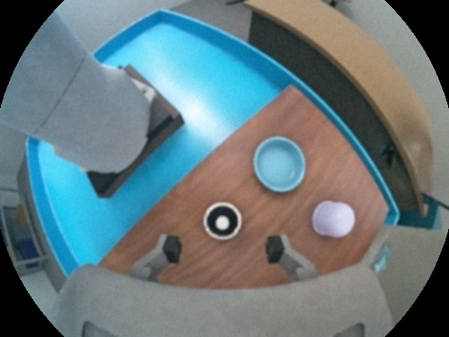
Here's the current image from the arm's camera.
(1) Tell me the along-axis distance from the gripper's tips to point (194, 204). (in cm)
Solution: 8.5 centimetres
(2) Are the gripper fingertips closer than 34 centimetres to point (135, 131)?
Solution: yes
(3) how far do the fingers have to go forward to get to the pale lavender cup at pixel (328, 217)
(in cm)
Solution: 4.4 centimetres
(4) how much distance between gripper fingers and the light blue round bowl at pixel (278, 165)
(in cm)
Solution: 13.8 centimetres
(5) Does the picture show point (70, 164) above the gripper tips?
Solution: yes
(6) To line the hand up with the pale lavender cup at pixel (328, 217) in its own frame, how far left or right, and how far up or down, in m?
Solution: right 0.133 metres, then down 0.025 metres
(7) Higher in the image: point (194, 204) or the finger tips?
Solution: point (194, 204)
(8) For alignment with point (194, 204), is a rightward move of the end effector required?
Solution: no
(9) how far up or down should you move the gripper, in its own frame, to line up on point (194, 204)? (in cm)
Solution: down 3.0 centimetres
